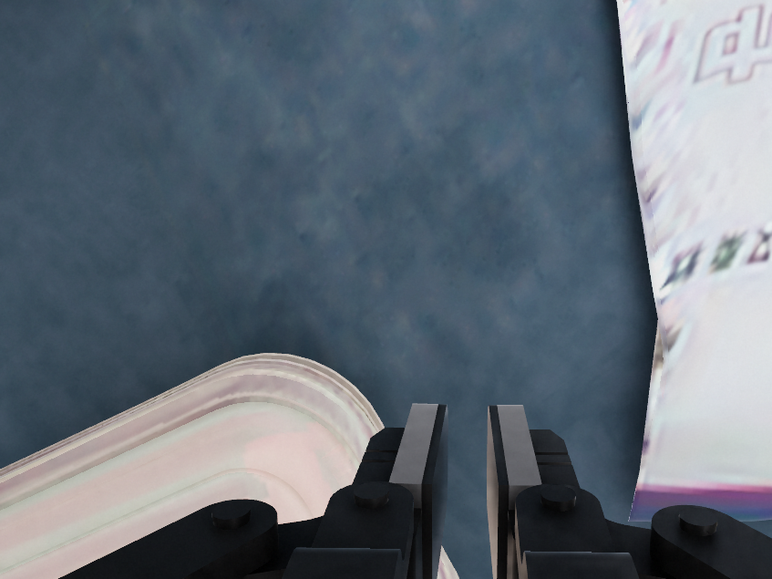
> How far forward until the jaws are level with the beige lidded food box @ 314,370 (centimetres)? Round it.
10 cm.
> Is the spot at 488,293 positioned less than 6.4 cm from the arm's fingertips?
Nope.
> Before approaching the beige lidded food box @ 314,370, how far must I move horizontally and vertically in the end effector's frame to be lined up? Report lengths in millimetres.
49 mm to the left, 14 mm down.
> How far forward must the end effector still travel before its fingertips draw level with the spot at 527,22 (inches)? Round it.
6 in.
